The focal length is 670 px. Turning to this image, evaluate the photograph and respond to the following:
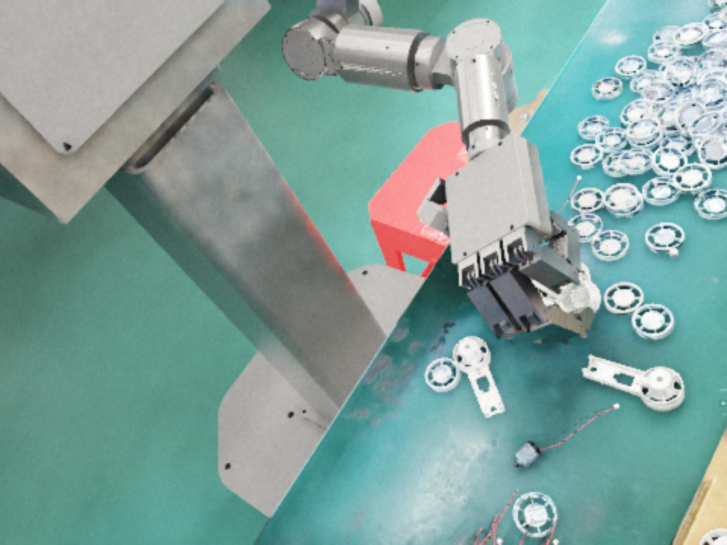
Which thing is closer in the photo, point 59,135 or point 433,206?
point 59,135

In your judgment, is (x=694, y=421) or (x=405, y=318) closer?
(x=694, y=421)

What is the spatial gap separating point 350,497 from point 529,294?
11.32 inches

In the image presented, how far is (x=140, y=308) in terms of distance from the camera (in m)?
2.214

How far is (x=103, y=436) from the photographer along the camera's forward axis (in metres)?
1.918

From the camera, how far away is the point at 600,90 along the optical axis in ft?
3.013

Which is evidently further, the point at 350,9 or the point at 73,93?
the point at 350,9

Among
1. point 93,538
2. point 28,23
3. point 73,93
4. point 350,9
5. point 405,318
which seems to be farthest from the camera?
point 93,538

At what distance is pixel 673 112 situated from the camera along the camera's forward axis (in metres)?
0.827

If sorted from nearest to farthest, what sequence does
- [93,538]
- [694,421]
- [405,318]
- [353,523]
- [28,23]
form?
[28,23] < [694,421] < [353,523] < [405,318] < [93,538]

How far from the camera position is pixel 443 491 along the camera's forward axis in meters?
0.665

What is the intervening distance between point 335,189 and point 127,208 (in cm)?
144.5

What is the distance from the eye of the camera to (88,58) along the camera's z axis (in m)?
0.567

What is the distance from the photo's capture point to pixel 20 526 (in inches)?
72.11

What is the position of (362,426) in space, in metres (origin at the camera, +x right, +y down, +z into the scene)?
(-0.001, 0.172, 0.746)

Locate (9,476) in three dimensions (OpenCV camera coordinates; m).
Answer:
(-1.049, 0.604, 1.966)

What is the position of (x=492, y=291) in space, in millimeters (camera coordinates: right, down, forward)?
(120, 18, 619)

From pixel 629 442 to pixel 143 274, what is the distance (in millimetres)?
1982

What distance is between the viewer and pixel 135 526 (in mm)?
1686

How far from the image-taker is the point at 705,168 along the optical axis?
2.508 feet

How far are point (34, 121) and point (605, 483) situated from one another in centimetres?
58.9

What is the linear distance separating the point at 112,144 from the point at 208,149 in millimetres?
119

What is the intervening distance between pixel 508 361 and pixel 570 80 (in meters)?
0.464
